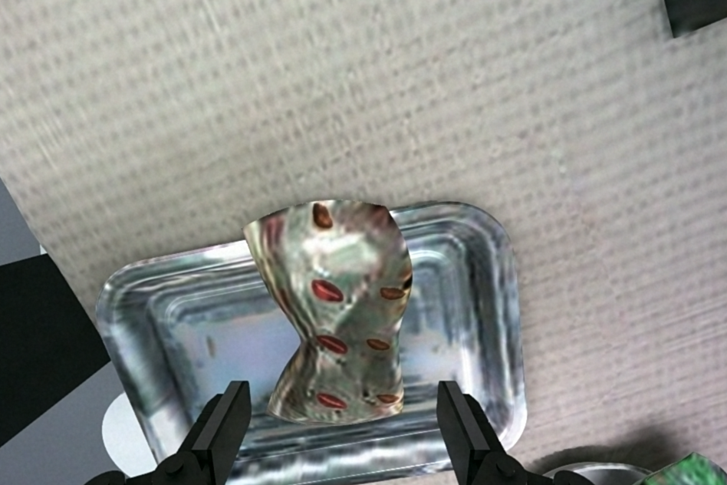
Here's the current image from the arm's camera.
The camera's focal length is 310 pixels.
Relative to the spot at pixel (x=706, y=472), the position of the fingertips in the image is higher.
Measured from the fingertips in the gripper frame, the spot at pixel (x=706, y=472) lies 23 centimetres to the right, 9 centimetres down and 3 centimetres forward.
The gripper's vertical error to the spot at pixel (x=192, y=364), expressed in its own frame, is 4 centimetres down.
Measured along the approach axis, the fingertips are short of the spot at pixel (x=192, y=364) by 7 centimetres.
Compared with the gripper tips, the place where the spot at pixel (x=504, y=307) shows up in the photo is higher.
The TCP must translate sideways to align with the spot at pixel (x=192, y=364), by 11 centimetres to the left.
